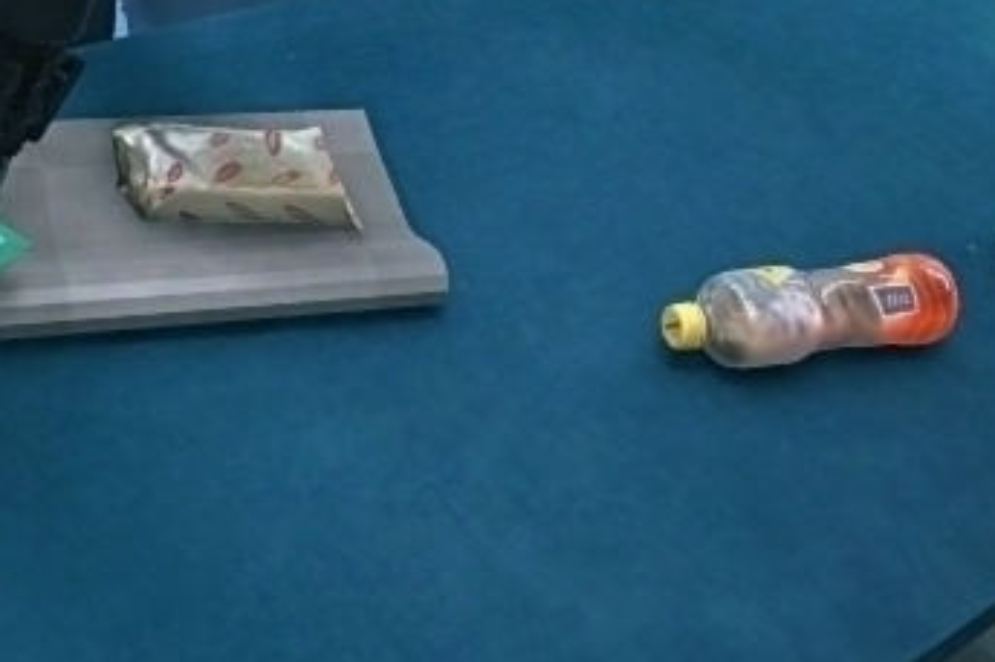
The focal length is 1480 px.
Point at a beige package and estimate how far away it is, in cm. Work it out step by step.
Location: (313, 189)
Opposite edges: (116, 170), (338, 179)
Apparent span = √((338 − 116)² + (179 − 170)²) = 222 px
True span ≈ 15.6 cm
Depth = focal length × true span ÷ apparent span = 1480 × 15.6 ÷ 222 = 104.0 cm
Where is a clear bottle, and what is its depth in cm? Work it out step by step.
Location: (805, 316)
Opposite edges: (821, 269), (830, 349)
Apparent span = √((830 − 821)² + (349 − 269)²) = 81 px
True span ≈ 5.5 cm
Depth = focal length × true span ÷ apparent span = 1480 × 5.5 ÷ 81 = 100.5 cm
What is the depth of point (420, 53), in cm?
124.1
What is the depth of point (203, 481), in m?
0.88
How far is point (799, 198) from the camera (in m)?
1.18
